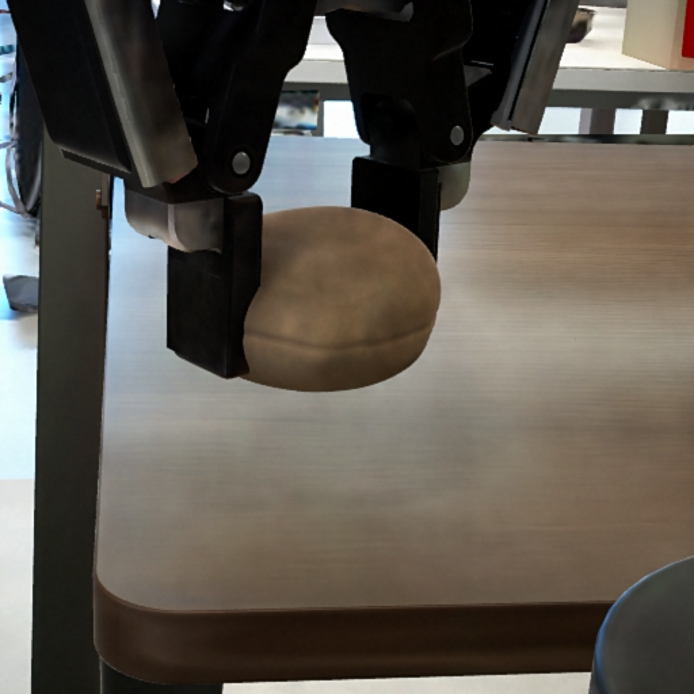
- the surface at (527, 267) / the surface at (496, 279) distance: 2.1 centimeters
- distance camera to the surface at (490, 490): 31.5 centimeters
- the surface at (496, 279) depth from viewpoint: 47.1 centimeters
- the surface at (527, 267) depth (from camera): 48.7 centimeters
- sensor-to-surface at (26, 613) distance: 162.3 centimeters
